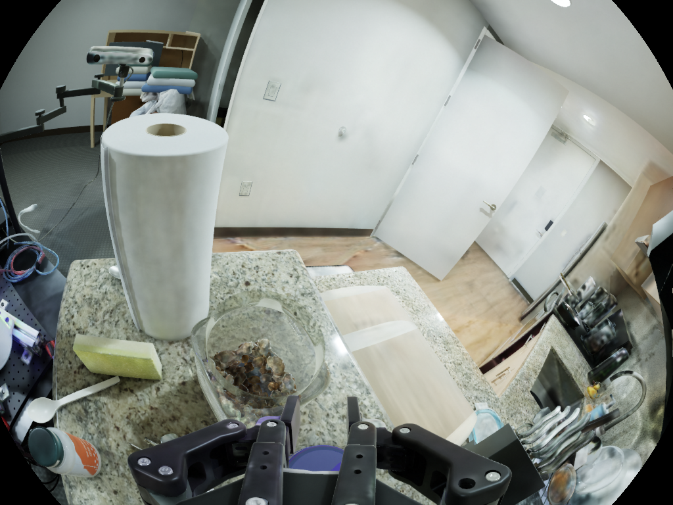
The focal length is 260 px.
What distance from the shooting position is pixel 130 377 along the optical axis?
0.24 metres

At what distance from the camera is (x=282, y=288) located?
0.48 metres

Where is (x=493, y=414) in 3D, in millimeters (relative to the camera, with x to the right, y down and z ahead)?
(440, 453, 525)

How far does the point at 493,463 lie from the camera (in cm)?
5.6

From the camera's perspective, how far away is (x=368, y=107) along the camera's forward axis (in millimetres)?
1617

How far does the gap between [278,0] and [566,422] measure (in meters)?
1.89

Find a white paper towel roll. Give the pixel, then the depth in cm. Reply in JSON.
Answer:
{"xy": [152, 255], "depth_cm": 20.9}

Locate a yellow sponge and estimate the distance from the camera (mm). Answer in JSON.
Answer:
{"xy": [127, 360], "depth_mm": 214}

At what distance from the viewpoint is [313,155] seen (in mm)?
1731

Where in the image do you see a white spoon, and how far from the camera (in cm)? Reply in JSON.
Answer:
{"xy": [89, 392], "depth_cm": 18.8}

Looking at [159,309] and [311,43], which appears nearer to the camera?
[159,309]

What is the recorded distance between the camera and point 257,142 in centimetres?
147.3

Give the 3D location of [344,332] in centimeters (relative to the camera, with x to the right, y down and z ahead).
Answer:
(1.9, 18.0, 56.3)

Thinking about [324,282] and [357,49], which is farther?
[357,49]

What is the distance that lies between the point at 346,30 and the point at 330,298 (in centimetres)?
152.7

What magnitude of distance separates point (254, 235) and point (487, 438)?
1977mm

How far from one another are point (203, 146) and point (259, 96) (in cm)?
138.8

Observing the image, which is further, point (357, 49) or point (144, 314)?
point (357, 49)

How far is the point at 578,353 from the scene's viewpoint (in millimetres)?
1003

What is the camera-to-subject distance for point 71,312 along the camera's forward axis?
244 mm
